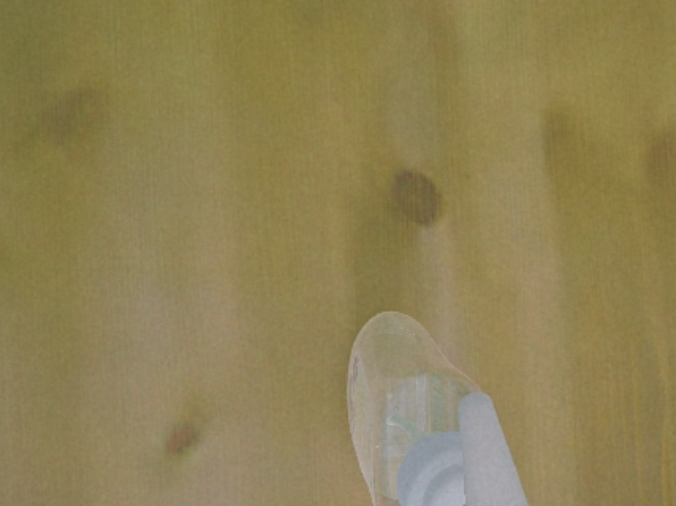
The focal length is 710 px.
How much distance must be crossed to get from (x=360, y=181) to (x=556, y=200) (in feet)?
0.296

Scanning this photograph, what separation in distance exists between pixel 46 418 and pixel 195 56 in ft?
0.557

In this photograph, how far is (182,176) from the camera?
31.1 centimetres

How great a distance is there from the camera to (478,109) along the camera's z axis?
0.318 metres

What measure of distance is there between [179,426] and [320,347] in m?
0.070

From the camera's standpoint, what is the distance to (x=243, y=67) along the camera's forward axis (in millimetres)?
313

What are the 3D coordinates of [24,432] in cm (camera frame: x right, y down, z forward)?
(-13.4, 7.7, 30.5)

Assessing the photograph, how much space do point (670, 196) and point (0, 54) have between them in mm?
305

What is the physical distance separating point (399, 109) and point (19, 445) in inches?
8.67

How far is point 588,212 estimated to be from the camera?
32.0cm

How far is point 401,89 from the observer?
1.039 ft

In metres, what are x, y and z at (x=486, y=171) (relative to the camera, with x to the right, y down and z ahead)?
(0.067, -0.037, 0.318)

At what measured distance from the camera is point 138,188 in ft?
1.017

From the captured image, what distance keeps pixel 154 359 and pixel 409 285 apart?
0.382ft

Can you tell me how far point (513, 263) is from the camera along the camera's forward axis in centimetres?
31.7

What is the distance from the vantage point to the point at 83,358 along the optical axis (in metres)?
0.307

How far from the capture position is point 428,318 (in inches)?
12.40

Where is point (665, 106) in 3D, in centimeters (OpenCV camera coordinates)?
(15.2, -6.8, 32.3)
